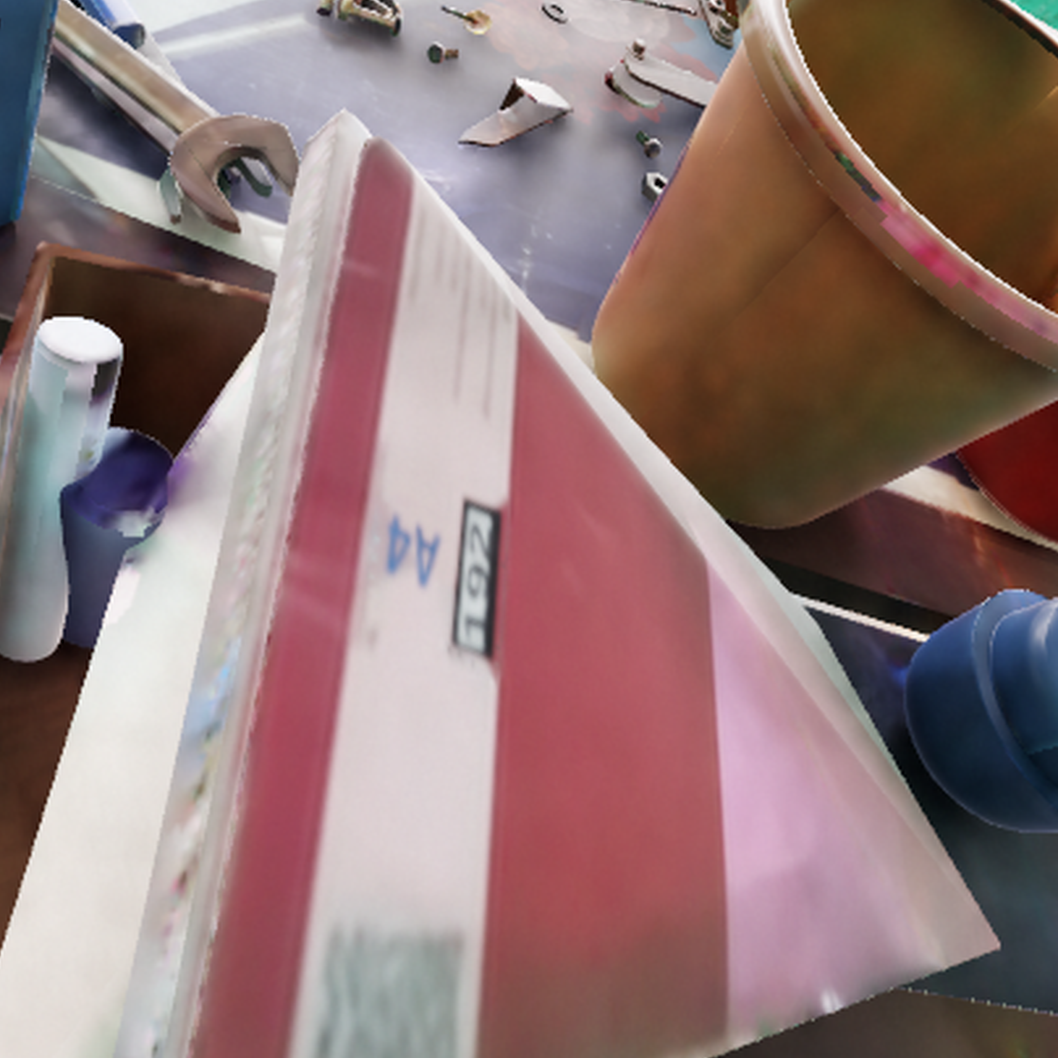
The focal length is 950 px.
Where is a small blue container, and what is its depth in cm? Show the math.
Position in the image: (1014, 718)
Endpoints: (1037, 594), (1037, 832)
Size in pixels = 832 − 594 = 238 px
True size ≈ 8.7 cm
Depth = focal length × true size / size in pixels = 950 × 8.7 / 238 = 34.7 cm
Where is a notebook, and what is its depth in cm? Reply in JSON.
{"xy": [511, 763], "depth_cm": 15.7}
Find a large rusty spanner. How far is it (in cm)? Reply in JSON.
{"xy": [263, 142], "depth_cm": 31.6}
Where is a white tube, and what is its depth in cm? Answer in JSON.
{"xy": [48, 462], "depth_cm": 19.5}
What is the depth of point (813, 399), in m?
0.292
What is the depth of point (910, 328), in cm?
25.7
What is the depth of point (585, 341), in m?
0.379
